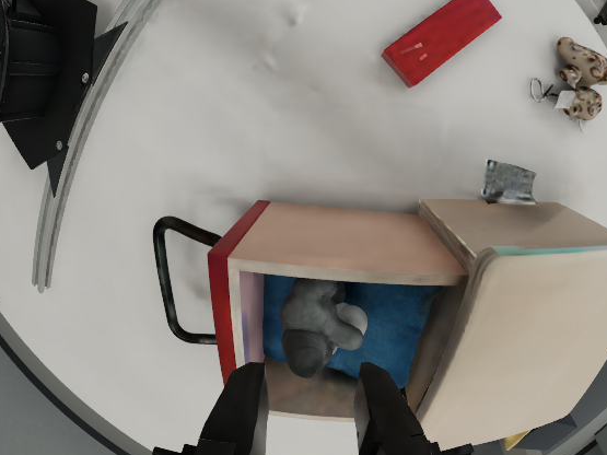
finger alignment to the red block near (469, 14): Right: 0.104 meters; up: 0.172 meters.
the spotted plush toy near (583, 104) left/right of gripper: Right.
offset to the spot at pixel (168, 387), gripper frame: Left: 0.172 meters; down: 0.203 meters; forward: 0.130 meters.
wrist image vertical delta from the gripper axis to the grey plush toy near (306, 313): Up: 0.010 meters.
